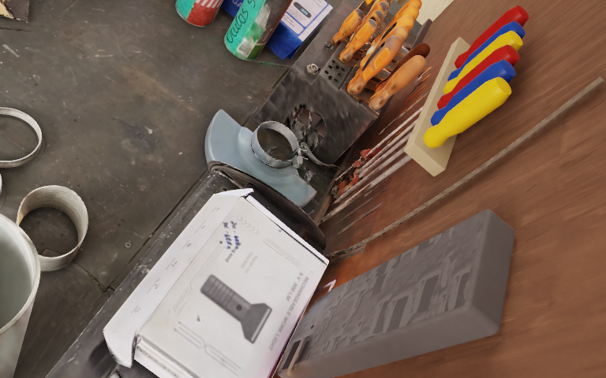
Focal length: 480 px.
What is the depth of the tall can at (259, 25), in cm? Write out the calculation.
True size ≈ 6.5 cm
Edges: (237, 11), (272, 33)
Apparent size = √((272 - 237)² + (33 - 11)²) = 41 px
Depth = focal length · true size / apparent size = 480 · 6.5 / 41 = 76.1 cm
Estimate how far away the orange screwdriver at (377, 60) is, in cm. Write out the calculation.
True size ≈ 10.1 cm
Edges: (348, 90), (400, 38)
Apparent size = √((400 - 348)² + (90 - 38)²) = 74 px
Depth = focal length · true size / apparent size = 480 · 10.1 / 74 = 65.5 cm
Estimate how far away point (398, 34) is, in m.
0.623
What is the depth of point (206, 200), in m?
0.531
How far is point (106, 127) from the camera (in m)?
0.635
